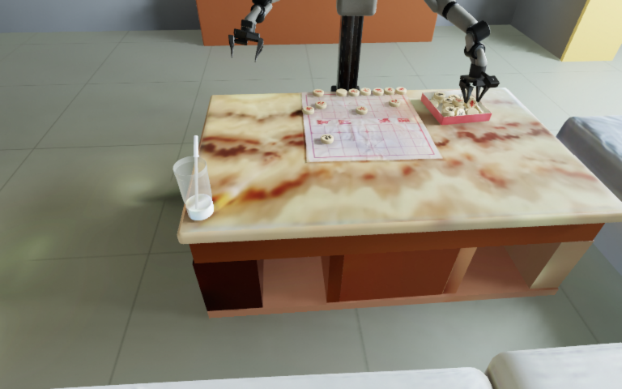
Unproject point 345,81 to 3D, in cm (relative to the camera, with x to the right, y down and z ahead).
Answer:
(17.9, -58.8, 198.0)

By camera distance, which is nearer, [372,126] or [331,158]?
[331,158]

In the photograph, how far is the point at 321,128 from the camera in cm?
140.6

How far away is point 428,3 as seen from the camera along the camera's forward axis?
1.480 meters

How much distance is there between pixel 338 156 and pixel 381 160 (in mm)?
143

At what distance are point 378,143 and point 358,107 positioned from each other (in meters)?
0.236

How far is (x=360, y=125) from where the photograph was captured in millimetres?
1426

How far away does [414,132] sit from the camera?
4.566ft

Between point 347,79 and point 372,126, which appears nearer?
point 372,126

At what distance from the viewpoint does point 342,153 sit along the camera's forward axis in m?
1.288

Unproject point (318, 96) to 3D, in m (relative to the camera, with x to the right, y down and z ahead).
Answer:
(0.032, -0.410, 1.585)

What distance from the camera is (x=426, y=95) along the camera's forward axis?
1.571 metres

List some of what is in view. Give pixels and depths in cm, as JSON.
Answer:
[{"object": "red box", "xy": [427, 98], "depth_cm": 152.4}, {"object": "clear cup", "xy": [198, 195], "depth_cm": 98.8}, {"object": "chess board sheet", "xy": [351, 143], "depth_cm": 133.2}]

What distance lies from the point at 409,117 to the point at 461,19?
38.9cm

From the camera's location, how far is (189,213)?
1035 millimetres

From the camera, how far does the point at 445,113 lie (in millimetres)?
1412

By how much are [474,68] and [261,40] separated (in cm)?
82.0

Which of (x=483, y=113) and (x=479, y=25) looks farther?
(x=483, y=113)
